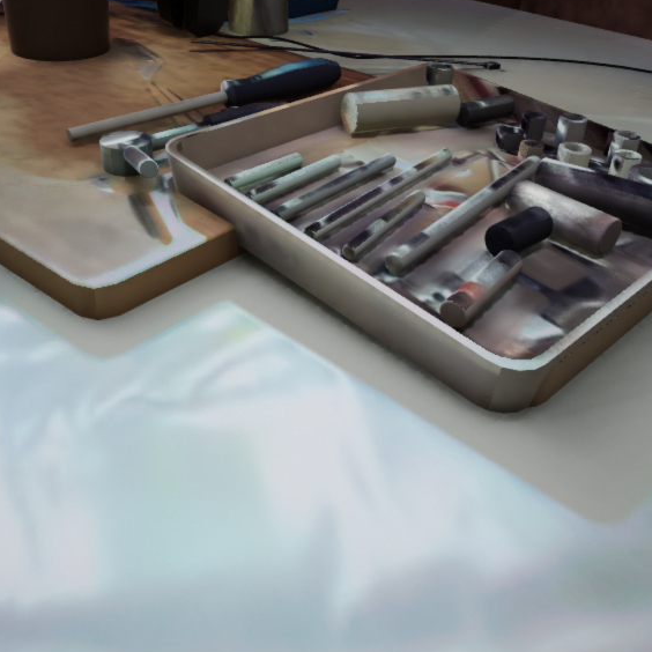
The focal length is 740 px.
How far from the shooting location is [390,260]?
1.373 feet

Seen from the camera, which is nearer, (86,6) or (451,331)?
(451,331)

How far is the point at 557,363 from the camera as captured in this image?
365 millimetres

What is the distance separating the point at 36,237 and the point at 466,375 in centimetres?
26.7

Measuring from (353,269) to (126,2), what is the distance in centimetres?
82.3

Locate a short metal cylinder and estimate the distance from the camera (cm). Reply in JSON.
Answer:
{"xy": [471, 302], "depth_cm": 37.6}

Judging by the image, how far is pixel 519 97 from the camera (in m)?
0.641

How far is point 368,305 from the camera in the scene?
40.0 cm

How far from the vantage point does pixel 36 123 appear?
1.962ft

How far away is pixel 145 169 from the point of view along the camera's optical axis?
0.467 meters

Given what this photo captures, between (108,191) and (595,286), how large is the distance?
1.047 ft

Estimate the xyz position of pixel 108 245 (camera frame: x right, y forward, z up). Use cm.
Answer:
(-12.9, 44.0, 4.8)

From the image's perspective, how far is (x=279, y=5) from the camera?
3.093 ft

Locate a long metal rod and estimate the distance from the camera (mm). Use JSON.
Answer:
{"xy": [422, 241], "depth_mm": 431}

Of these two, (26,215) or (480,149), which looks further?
(480,149)

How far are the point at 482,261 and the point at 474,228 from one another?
4.3cm

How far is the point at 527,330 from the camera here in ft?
1.260

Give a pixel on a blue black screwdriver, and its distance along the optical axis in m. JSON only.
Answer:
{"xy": [267, 87], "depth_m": 0.643}

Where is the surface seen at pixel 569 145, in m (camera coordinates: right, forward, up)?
(0.183, 0.555, 0.136)

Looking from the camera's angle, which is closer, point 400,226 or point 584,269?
point 584,269
